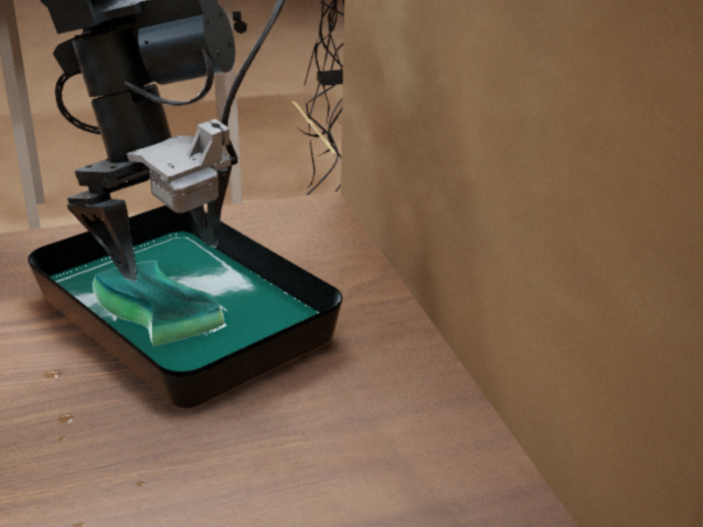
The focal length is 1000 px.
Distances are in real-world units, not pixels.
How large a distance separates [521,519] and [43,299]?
0.51 metres

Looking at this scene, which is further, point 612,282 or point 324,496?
point 324,496

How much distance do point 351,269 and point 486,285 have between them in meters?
0.24

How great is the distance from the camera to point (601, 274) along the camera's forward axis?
618 mm

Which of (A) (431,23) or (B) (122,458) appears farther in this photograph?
(A) (431,23)

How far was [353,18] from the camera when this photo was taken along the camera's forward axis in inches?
40.35

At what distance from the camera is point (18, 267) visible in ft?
3.32

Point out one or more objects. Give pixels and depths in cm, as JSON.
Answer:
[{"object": "green sponge", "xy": [179, 317], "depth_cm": 86.3}]

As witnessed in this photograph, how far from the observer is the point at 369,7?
0.97 meters

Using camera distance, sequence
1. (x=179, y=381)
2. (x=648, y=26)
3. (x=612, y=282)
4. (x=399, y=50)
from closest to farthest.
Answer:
(x=648, y=26), (x=612, y=282), (x=179, y=381), (x=399, y=50)

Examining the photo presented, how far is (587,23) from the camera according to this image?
59.3cm

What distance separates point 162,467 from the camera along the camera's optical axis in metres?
0.75

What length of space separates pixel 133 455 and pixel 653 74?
0.47 metres

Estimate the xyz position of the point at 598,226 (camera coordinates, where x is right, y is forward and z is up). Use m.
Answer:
(0.151, 0.614, 0.023)

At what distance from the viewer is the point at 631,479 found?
2.032 feet

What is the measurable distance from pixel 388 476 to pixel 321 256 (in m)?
0.34

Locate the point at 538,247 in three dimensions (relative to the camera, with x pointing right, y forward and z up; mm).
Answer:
(130, 696, 11)

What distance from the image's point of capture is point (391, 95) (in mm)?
948
